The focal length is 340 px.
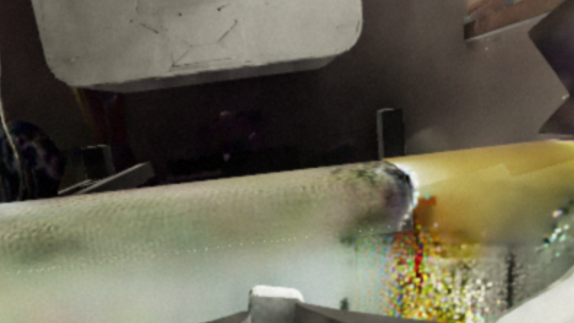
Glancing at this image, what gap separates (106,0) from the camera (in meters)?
0.518

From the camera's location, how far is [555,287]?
0.088 meters

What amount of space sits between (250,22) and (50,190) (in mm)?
367

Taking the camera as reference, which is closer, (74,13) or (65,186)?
(74,13)

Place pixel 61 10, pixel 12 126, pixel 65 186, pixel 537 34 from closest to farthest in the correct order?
pixel 537 34 < pixel 12 126 < pixel 61 10 < pixel 65 186

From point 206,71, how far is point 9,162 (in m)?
0.297

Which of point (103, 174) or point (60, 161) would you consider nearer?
point (60, 161)

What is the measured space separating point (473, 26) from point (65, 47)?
0.798 metres

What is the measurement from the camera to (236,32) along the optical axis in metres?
0.543

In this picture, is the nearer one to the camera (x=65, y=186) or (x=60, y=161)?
(x=60, y=161)

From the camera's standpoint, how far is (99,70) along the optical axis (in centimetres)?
53.2

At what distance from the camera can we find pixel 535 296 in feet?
0.295

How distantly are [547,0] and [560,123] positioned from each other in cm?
48.9

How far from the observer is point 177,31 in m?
0.533

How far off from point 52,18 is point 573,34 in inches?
24.60

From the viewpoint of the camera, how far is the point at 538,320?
0.316 feet

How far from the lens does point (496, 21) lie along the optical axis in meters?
0.714

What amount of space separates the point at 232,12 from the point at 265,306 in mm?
526

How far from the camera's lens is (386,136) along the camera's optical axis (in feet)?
2.626

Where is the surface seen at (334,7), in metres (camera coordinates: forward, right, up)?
(0.548, 0.070, 0.236)

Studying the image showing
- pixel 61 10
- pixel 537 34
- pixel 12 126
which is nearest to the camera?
pixel 537 34

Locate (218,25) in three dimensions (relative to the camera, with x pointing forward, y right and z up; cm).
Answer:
(53.7, -10.8, 21.0)

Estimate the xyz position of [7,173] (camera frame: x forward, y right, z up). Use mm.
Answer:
(349, -297, -12)
